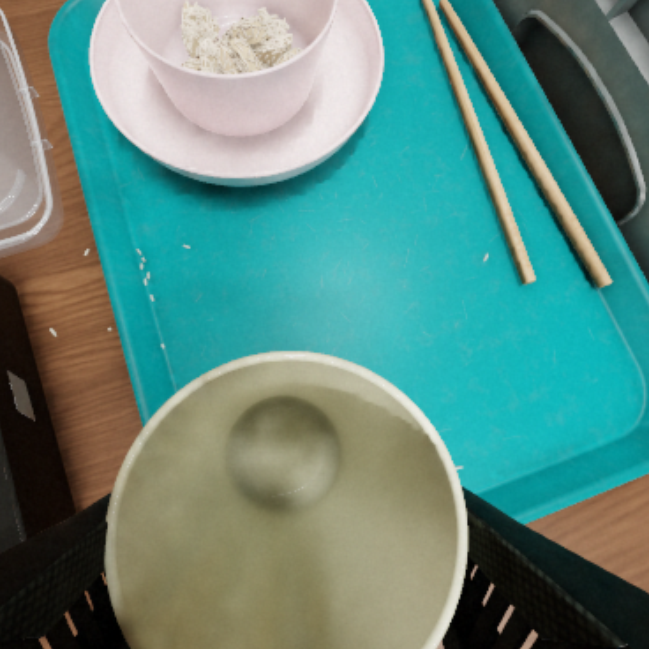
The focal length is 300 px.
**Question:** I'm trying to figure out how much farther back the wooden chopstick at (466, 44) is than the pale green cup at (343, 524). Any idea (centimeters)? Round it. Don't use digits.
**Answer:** Sixteen centimetres.

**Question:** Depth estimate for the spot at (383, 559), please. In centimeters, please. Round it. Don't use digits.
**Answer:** Eight centimetres.

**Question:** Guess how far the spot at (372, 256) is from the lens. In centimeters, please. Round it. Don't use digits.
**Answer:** Twenty-one centimetres.

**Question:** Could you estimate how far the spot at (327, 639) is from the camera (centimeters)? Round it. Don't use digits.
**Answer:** Seven centimetres.

